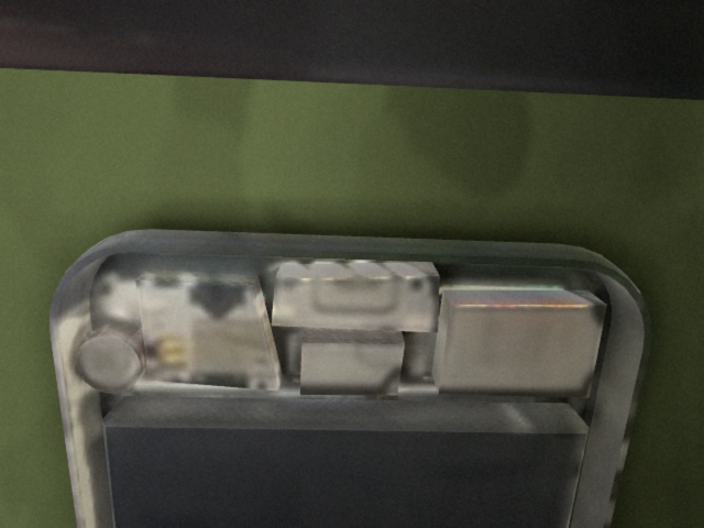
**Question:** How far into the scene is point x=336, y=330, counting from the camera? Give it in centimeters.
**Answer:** Estimated at 6.8 cm.

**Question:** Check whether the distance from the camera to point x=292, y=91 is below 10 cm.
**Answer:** Yes

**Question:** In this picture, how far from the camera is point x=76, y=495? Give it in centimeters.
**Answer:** 6.8 cm, roughly.

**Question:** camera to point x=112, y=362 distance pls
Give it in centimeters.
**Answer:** About 6.5 cm from the camera.

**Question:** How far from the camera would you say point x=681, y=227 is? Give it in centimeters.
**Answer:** It's about 6.8 cm away.

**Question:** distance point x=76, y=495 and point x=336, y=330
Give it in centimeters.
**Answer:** Just about 4.0 cm.

